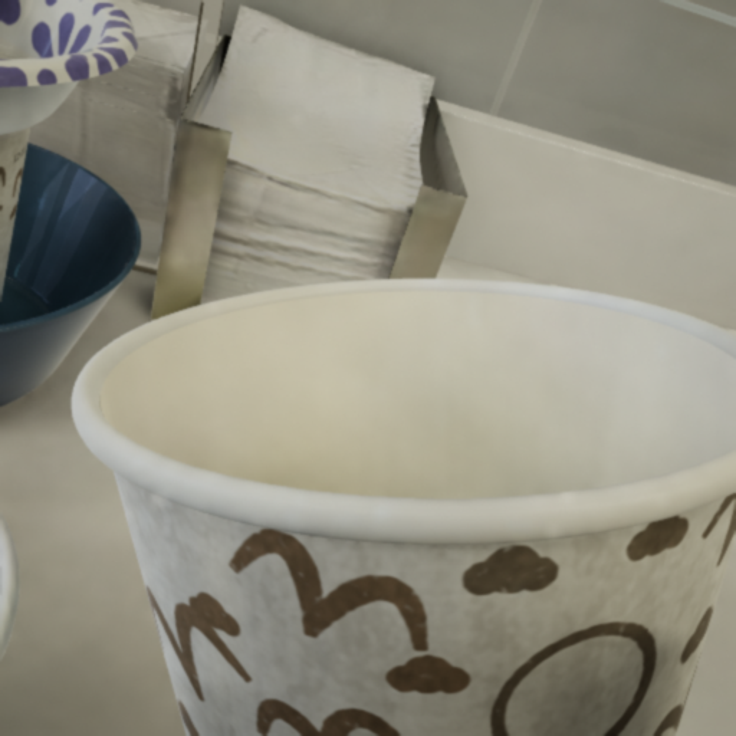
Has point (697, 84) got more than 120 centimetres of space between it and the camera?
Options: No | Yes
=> No
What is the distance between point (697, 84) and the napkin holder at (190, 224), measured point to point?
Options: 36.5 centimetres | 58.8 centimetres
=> 36.5 centimetres
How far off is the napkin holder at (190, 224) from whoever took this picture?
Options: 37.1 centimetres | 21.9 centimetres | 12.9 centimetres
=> 37.1 centimetres
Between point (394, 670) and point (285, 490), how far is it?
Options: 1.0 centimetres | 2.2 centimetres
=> 2.2 centimetres
